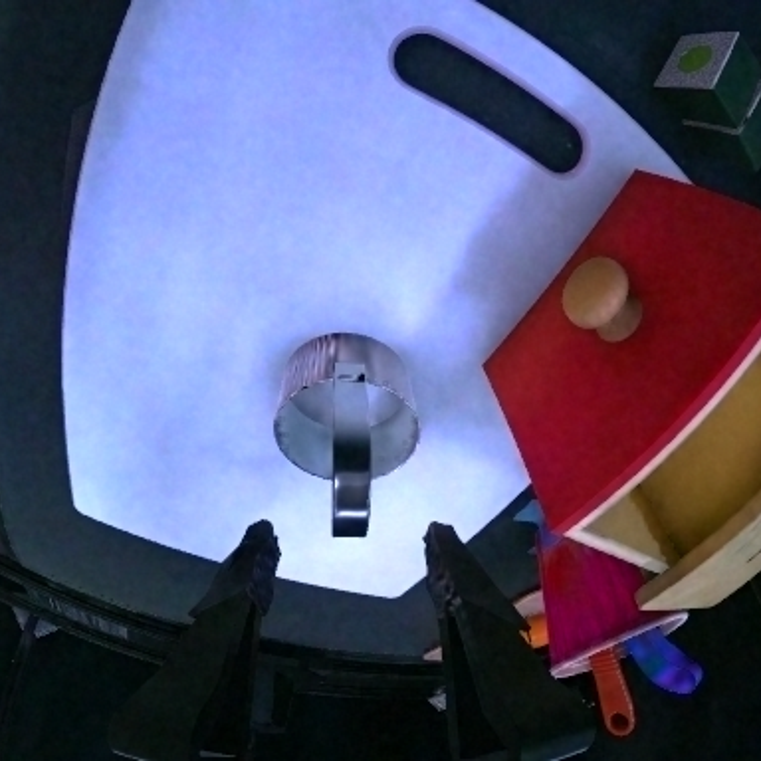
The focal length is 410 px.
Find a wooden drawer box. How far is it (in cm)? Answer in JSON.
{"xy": [643, 383], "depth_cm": 9.1}
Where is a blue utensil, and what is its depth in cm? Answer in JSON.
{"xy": [680, 680], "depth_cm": 14.5}
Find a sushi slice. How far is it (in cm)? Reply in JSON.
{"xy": [714, 139], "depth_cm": 9.2}
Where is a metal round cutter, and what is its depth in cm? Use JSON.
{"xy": [312, 446], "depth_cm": 18.2}
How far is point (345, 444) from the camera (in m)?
0.12
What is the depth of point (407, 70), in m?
0.11
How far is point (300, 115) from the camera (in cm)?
11.8
